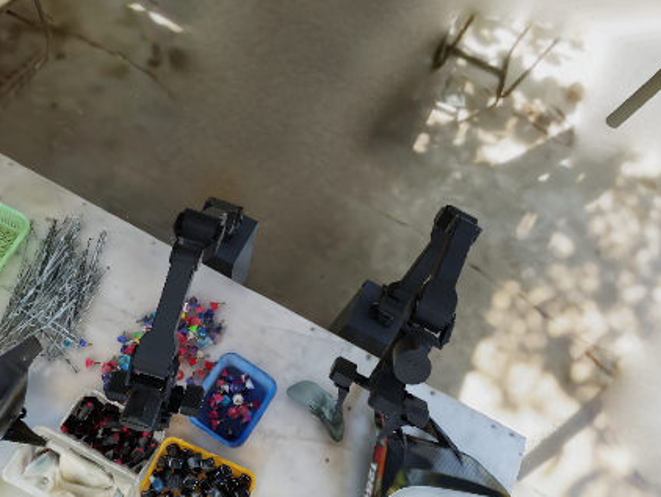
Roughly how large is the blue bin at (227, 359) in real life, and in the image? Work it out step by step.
True size: about 18.3 cm
Edges: (208, 435), (255, 365)
Apparent size = sqrt((255 - 208)^2 + (435 - 365)^2) = 84 px
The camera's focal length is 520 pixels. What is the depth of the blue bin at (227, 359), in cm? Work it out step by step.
Distance from the camera = focal length * true size / apparent size = 520 * 18.3 / 84 = 113.3 cm
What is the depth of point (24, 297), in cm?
116.0
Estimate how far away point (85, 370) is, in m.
1.141
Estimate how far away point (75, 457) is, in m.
1.015
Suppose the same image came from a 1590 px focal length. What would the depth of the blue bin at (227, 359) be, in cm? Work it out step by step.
Distance from the camera = focal length * true size / apparent size = 1590 * 18.3 / 84 = 346.4 cm
